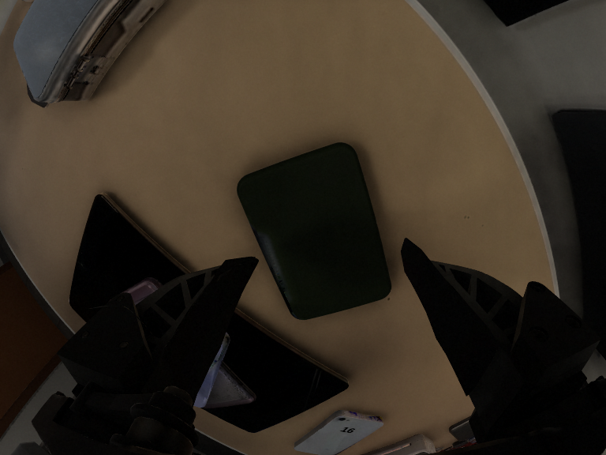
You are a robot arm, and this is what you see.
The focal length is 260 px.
I'd like the distance from the camera to the white phone @ (352, 432). Answer in a sentence. It's about 217 mm away.
how far away is the spot at pixel (162, 305) from the white phone @ (352, 432)
Tell me briefly. Roughly 259 mm in a straight line.
From where this photo was taken, how far away is the spot at pixel (328, 195)? Tell me briefly. About 132 mm from the camera.
what depth is the spot at pixel (474, 274) at
Tell me briefly. 82 mm from the camera.
i need the depth for the dark green slab @ (304, 211)
Tell me briefly. About 135 mm.
